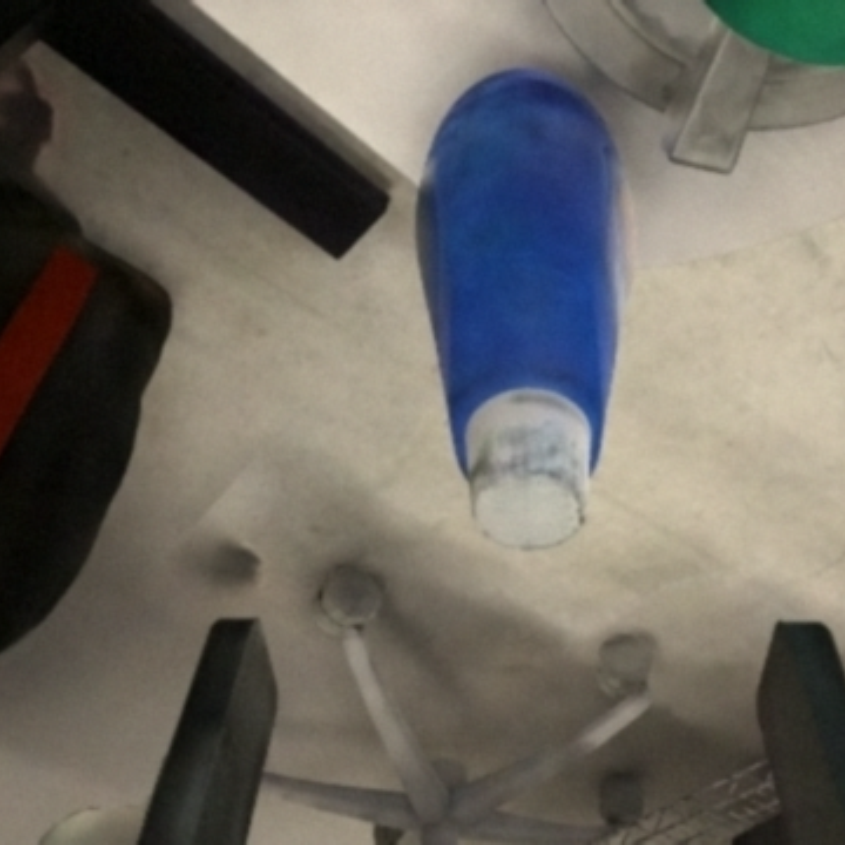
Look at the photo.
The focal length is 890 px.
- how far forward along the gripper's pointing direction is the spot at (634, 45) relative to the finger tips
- The forward distance from the fingertips along the approach axis to the spot at (634, 45) is 0.133 m.
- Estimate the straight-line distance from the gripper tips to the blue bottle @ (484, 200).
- The gap from the gripper tips to the blue bottle @ (484, 200) is around 0.088 m.
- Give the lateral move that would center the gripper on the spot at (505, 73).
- The left/right displacement of the spot at (505, 73) relative to the tool tip is 0.002 m left.
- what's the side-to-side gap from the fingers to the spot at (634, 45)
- The left/right gap between the gripper fingers and the spot at (634, 45) measures 0.029 m right.
